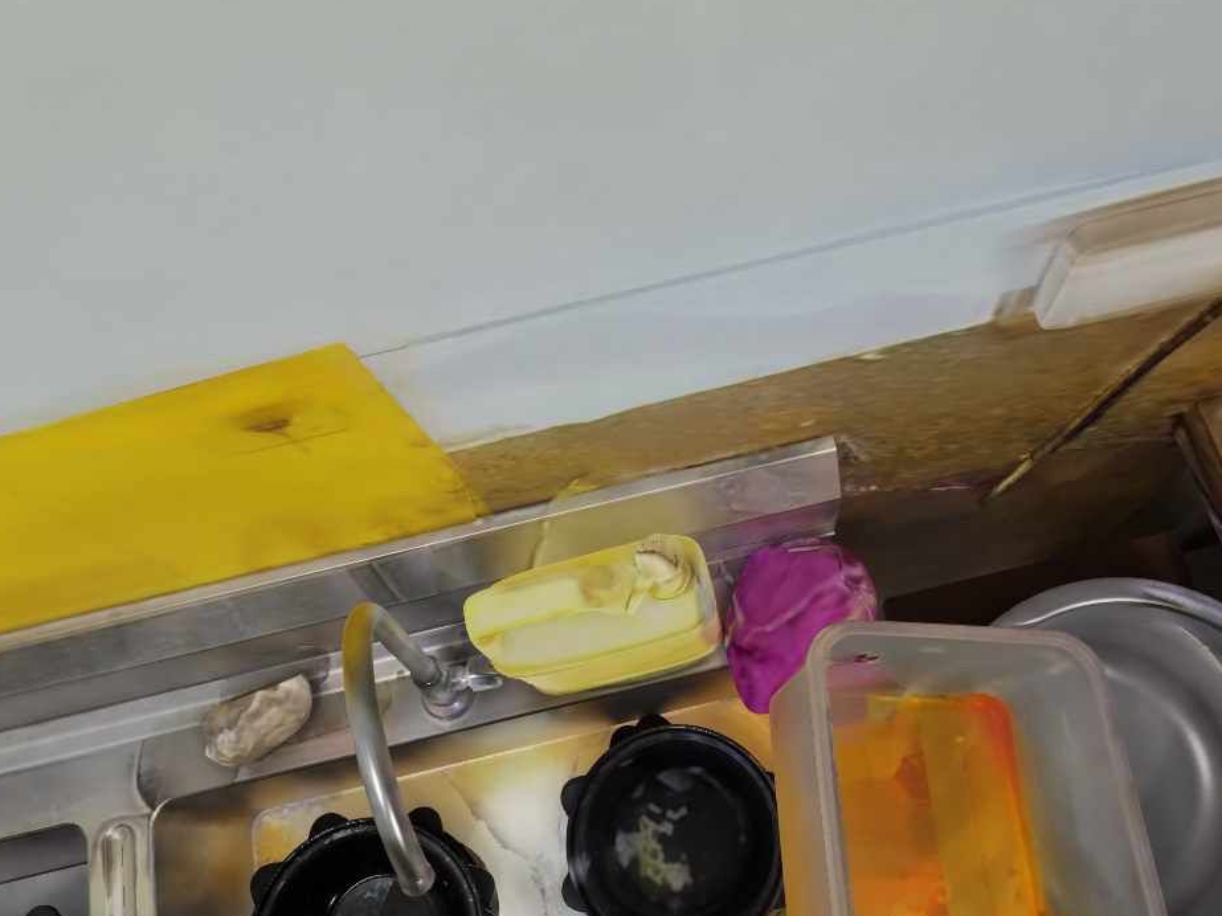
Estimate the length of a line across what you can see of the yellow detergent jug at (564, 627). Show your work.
Real span ≈ 15.3 cm
Edge pixels: (479, 651), (713, 588)
Span in pixels = √((713 - 479)² + (651 - 588)²) = 242 px
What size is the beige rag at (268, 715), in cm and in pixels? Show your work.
Real span ≈ 8.7 cm
Edge pixels: (206, 747), (312, 694)
Span in pixels = √((312 - 206)² + (747 - 694)²) = 119 px
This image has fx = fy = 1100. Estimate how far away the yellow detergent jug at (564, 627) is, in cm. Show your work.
Distance = focal length × real span / span in pixels = 1100 × 15.3 / 242 = 69.5 cm
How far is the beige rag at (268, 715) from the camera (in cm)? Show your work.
Distance = focal length × real span / span in pixels = 1100 × 8.7 / 119 = 80.4 cm
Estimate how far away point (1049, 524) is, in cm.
122.4
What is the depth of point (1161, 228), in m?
0.563
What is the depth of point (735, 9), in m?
0.369
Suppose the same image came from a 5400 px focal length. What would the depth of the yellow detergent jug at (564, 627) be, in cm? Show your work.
Distance = focal length × real span / span in pixels = 5400 × 15.3 / 242 = 341.4 cm
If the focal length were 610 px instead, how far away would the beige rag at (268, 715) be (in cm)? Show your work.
Distance = focal length × real span / span in pixels = 610 × 8.7 / 119 = 44.6 cm
